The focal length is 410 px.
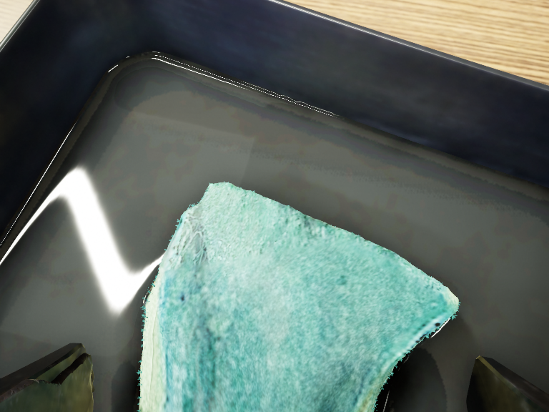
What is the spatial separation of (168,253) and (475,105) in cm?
8.8

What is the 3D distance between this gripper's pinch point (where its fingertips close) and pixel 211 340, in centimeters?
1.7

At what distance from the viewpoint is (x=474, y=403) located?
91 millimetres

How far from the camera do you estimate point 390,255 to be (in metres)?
0.095

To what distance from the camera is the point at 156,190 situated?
125 millimetres

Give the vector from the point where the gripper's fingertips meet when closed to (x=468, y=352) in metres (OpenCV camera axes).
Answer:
(0.050, 0.001, 0.015)

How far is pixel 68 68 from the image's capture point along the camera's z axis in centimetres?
12.3

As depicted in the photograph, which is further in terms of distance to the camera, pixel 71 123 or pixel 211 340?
pixel 71 123

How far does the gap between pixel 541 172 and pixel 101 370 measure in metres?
0.134

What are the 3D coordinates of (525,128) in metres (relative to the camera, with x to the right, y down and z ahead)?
(0.066, -0.021, 0.108)

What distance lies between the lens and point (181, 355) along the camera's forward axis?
9.4cm

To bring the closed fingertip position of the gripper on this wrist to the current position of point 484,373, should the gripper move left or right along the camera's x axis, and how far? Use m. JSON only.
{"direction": "right", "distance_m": 0.043}

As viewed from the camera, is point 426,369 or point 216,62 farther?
point 216,62

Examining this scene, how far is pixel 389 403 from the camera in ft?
0.345

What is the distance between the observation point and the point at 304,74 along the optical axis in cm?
12.3

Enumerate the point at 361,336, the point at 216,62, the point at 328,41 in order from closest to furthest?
the point at 361,336
the point at 328,41
the point at 216,62

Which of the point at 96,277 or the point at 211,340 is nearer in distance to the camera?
the point at 211,340

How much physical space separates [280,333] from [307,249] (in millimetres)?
20

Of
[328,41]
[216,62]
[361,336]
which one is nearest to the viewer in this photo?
[361,336]

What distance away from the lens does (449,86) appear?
10.7 cm

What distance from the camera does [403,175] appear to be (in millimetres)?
125

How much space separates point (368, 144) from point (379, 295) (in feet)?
0.178

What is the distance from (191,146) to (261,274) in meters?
0.054

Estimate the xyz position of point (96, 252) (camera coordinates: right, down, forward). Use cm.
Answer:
(-5.1, 1.4, 11.9)

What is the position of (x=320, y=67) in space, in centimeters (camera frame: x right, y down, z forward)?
(1.3, -4.0, 11.8)

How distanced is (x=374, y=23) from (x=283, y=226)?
104 mm
